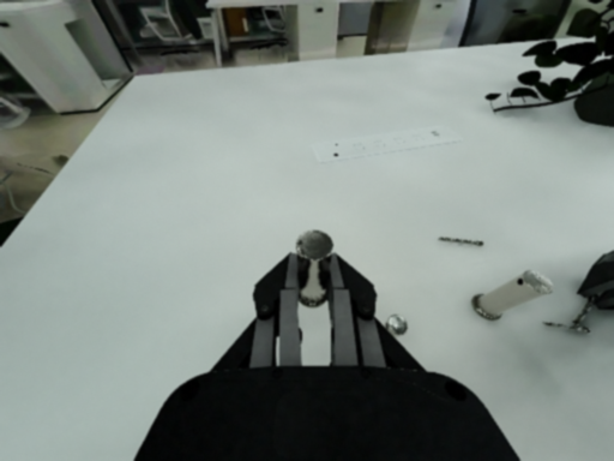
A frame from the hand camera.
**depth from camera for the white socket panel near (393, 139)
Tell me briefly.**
0.411 m.

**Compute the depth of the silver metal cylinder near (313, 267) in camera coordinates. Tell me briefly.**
Depth: 0.110 m.

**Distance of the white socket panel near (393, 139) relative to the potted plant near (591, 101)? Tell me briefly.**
Looks like 0.437 m.

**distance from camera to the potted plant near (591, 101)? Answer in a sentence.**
It's about 0.441 m away.

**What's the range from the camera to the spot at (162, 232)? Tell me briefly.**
0.283 m or so.

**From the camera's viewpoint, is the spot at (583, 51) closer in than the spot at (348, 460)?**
No.

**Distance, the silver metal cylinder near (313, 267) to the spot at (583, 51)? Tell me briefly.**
About 0.720 m.

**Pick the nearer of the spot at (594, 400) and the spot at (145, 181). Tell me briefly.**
The spot at (594, 400), it seems.

